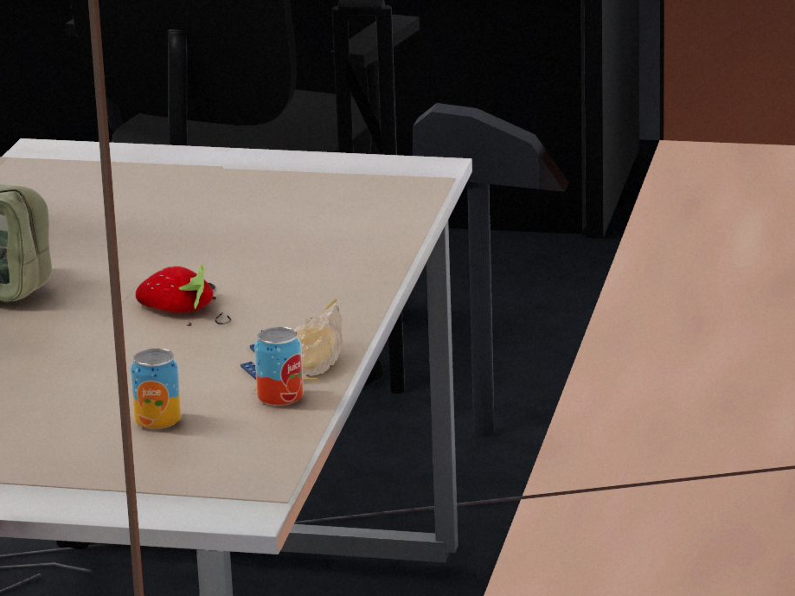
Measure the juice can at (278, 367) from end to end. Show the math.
True size ≈ 10.5 cm
Opposite edges: (276, 327), (280, 405)
Size in pixels = √((280 - 276)² + (405 - 327)²) = 78 px
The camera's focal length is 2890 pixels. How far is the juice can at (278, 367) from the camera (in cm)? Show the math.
Depth = focal length × true size / size in pixels = 2890 × 10.5 / 78 = 389.0 cm
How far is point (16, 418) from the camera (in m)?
3.802
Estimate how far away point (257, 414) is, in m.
3.791
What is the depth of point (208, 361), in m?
3.958
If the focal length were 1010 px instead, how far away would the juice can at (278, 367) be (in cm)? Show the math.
Depth = focal length × true size / size in pixels = 1010 × 10.5 / 78 = 136.0 cm
